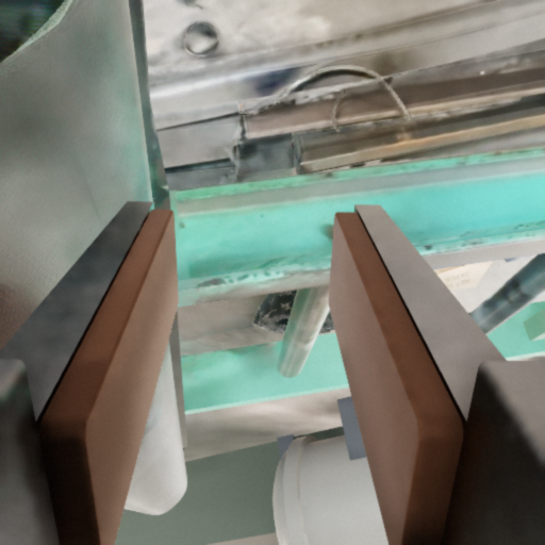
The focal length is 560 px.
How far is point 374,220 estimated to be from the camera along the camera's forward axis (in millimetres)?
75

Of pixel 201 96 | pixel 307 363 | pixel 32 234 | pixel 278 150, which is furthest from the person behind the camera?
pixel 278 150

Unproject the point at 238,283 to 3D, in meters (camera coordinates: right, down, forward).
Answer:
(-0.029, 0.010, 0.488)

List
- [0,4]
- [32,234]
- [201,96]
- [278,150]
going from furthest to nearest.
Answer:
[278,150] → [201,96] → [32,234] → [0,4]

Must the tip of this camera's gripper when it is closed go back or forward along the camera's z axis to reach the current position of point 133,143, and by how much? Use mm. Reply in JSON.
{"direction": "forward", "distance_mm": 54}

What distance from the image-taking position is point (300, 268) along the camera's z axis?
0.492 metres

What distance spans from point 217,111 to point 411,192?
854mm

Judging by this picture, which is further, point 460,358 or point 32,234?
point 32,234

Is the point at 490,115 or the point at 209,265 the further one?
the point at 490,115

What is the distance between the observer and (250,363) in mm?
1029

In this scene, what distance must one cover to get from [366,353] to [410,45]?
1.293 meters

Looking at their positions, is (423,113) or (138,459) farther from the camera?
(423,113)

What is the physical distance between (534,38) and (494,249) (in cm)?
96.9

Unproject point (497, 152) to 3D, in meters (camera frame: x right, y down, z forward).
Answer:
(0.223, -0.119, 0.555)

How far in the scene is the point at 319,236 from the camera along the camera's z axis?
545 mm

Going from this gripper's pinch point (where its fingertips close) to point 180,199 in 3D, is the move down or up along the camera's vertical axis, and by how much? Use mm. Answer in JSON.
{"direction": "up", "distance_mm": 65}

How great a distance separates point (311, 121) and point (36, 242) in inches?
50.62

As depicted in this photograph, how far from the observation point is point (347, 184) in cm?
54.3

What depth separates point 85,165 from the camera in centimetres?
11.4

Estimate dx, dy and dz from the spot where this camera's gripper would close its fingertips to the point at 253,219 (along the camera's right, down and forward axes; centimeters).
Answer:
(-1.6, -4.9, 46.6)

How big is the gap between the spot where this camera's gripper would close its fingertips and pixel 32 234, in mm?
54

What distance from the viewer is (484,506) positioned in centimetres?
3.5

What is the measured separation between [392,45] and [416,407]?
1.297m

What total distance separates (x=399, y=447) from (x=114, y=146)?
3.94 inches

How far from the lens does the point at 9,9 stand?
87mm

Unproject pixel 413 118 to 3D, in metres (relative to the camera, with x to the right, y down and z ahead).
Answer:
(0.359, -0.392, 1.427)

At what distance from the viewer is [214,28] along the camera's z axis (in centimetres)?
114.2
